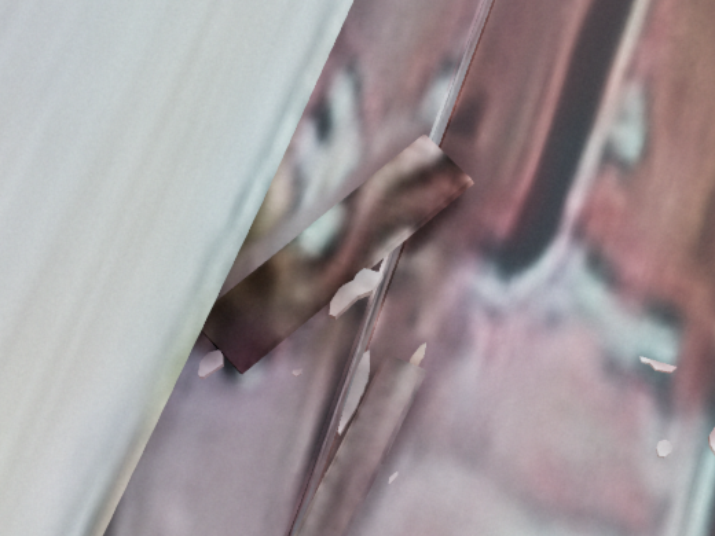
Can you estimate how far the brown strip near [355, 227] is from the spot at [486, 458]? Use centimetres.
6.0

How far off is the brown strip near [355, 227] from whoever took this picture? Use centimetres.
37.0

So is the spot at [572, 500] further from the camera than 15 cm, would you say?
Yes.

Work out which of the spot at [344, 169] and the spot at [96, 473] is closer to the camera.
spot at [96, 473]

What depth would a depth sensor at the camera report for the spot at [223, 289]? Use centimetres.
36.8

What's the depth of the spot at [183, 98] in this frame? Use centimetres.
34.2

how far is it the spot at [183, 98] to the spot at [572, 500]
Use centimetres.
11.9

